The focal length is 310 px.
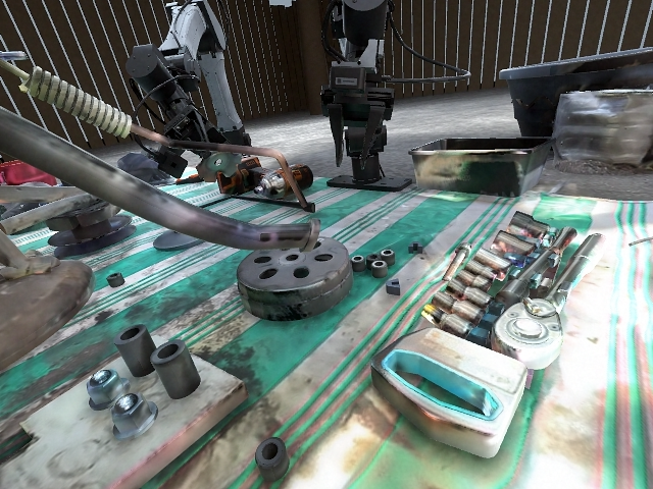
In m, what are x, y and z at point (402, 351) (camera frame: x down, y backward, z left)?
(0.082, -0.239, -0.058)

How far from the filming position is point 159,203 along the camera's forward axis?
0.169 metres

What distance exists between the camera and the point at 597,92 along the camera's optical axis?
1.917 feet

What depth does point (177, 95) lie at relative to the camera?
0.594m

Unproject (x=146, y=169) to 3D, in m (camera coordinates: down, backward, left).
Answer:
(-0.266, -1.107, 0.639)

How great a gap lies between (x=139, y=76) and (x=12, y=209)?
22.11 inches

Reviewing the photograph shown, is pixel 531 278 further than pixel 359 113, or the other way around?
pixel 359 113

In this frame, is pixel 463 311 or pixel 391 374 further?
pixel 463 311

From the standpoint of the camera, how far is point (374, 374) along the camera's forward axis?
230 mm

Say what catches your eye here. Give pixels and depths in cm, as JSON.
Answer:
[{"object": "dark grey hollow cylinder", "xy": [177, 359], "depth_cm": 22.4}, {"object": "black plastic tub", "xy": [516, 161], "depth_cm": 50.1}, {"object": "grey clutch bell", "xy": [269, 297], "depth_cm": 31.6}]

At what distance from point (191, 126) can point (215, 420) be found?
48.6cm

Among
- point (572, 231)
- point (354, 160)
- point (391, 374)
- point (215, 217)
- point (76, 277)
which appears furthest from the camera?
point (354, 160)

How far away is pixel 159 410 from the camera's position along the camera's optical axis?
22.8cm

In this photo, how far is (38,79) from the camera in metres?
0.126

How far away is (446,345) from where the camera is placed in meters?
0.239

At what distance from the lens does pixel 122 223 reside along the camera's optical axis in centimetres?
64.8

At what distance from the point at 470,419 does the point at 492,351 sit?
0.199 feet

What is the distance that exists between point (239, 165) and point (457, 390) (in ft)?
2.350
